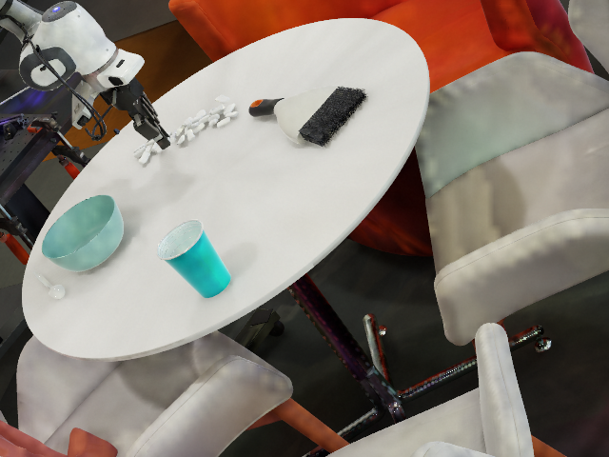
the turquoise cup @ (174, 249) further than 1 metre from cam Answer: yep
The white brush @ (314, 113) — depth, in metres? Round it. Answer: About 3.3 metres from the camera.
What's the range from the camera to the teal bowl @ (97, 239), in metres? Round it. Answer: Depth: 3.3 metres.
